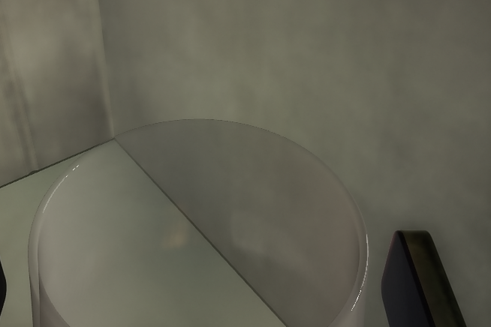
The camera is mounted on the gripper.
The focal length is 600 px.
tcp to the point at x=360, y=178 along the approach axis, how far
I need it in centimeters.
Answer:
2.1 centimeters.
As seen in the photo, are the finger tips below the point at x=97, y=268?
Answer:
No.
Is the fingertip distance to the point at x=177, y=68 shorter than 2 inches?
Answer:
No
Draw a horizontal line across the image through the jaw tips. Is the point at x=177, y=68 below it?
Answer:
No.
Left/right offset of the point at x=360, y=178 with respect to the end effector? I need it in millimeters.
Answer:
46 millimeters right, roughly.
